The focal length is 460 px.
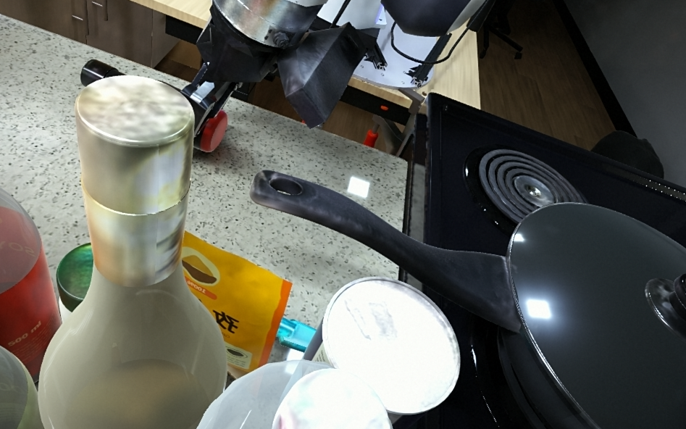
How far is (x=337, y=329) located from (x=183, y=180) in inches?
6.23

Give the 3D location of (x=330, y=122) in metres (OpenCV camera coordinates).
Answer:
(-0.057, -0.423, 2.113)

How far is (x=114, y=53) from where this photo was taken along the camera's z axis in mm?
1442

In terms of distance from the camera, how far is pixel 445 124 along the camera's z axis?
0.624 meters

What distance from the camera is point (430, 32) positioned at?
1.277 ft

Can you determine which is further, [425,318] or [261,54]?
[261,54]

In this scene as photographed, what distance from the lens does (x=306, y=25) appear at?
0.378 meters

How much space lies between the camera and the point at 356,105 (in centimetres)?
88.6

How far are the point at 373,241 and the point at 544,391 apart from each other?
15.7 centimetres

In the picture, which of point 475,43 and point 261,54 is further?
point 475,43

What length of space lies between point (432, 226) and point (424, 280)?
0.143m

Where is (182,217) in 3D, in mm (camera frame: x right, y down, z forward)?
(-50, 1, 144)

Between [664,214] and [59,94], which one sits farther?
[664,214]

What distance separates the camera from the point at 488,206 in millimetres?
523

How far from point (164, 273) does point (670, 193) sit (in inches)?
30.21

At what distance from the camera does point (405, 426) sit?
26.6cm

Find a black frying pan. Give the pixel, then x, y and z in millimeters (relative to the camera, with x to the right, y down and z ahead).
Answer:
[477,287], at (98, 53, 337)

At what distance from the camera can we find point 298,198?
298 mm
